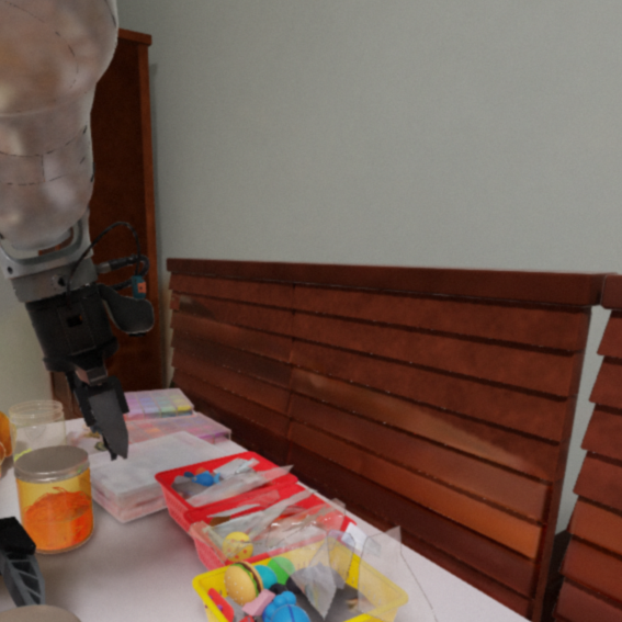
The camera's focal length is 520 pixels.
closer to camera (the plastic bag seen at (x=317, y=569) vs the point at (x=9, y=218)): The point at (x=9, y=218)
the point at (x=284, y=575) z-depth: 453 millimeters
which farther the point at (x=61, y=301) vs the point at (x=92, y=450): The point at (x=92, y=450)
depth at the point at (x=357, y=529): 482 millimeters
the point at (x=45, y=81) z-depth: 179 millimeters
the point at (x=150, y=566) camera depth: 518 millimeters
